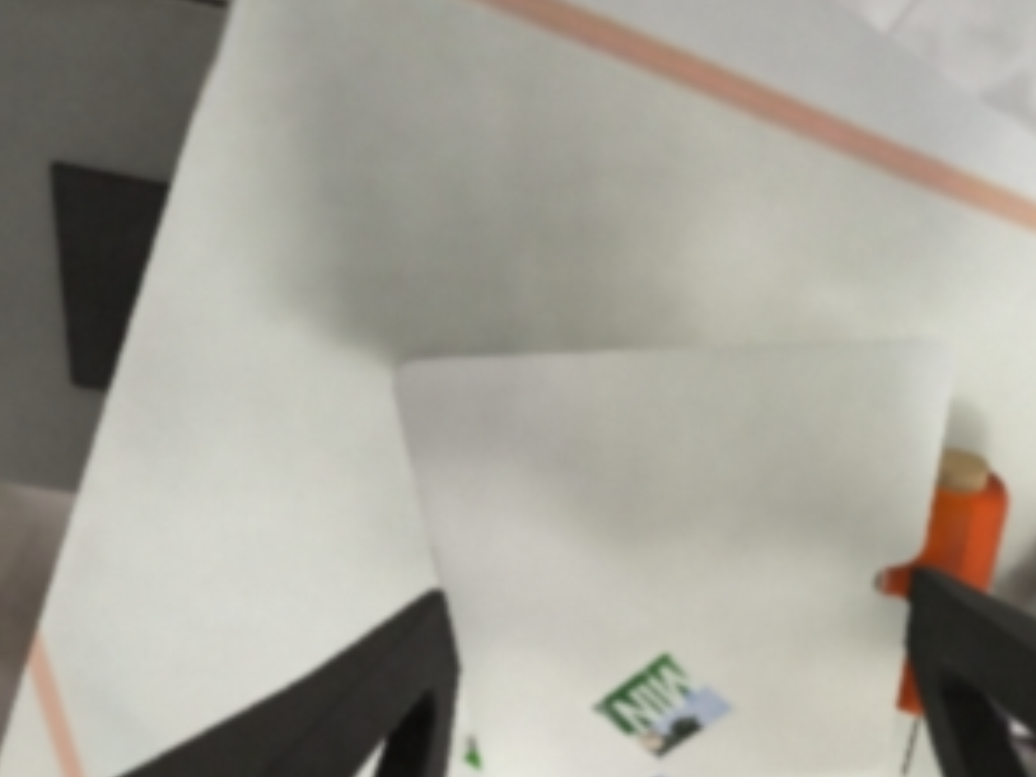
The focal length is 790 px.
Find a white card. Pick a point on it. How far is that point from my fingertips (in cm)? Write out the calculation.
Where the fingertips would meet: at (680, 611), depth ~ 12.2 cm
White card: at (771, 453), depth ~ 10.7 cm
Ahead = object depth - fingertip depth = 10.7 - 12.2 = -1.5 cm
Right of the fingertips ~ 1.2 cm
Down from the fingertips ~ -2.4 cm
Total distance = sqrt(ahead**2 + right**2 + down**2) = sqrt((-1.5)**2 + 1.2**2 + (-2.4)**2) = 3.1 cm
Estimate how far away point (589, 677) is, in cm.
12.5
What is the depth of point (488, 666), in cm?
12.3
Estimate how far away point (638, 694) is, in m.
0.177
